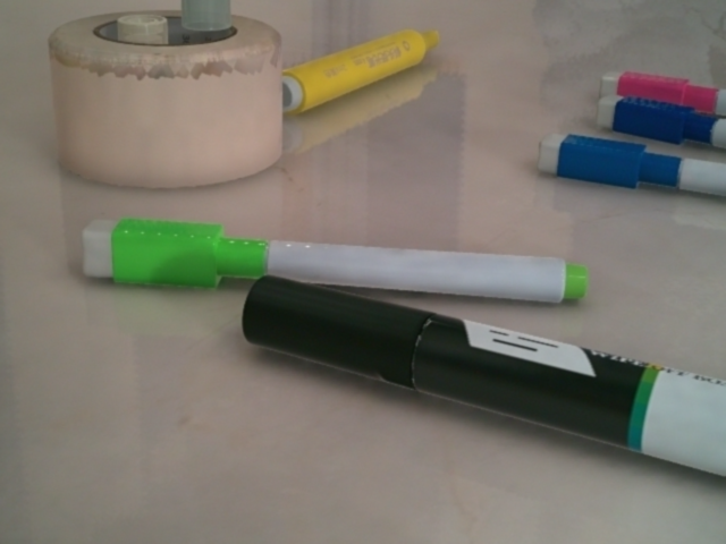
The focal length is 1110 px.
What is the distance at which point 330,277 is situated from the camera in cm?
25.4

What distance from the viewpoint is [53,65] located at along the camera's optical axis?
0.32 m

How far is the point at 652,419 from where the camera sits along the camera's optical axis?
18.9cm

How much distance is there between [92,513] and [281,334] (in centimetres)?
5.6

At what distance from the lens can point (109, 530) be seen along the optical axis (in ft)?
0.57

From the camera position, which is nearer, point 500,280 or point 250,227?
point 500,280

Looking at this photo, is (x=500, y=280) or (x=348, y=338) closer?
(x=348, y=338)

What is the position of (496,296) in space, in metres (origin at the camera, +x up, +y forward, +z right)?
(-0.006, 0.254, 0.031)

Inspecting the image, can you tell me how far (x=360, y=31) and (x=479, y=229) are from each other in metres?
0.26

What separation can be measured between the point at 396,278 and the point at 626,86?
196 mm

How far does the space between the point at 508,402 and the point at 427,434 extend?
0.052 feet

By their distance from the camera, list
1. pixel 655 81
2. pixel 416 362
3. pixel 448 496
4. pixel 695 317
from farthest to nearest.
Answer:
1. pixel 655 81
2. pixel 695 317
3. pixel 416 362
4. pixel 448 496

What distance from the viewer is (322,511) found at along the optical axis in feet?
0.59

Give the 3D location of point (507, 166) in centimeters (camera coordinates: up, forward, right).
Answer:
(3.3, 34.7, 4.5)

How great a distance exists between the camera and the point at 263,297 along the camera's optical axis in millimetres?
222

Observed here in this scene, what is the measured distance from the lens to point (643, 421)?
190mm

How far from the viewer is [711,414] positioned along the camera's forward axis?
185 mm
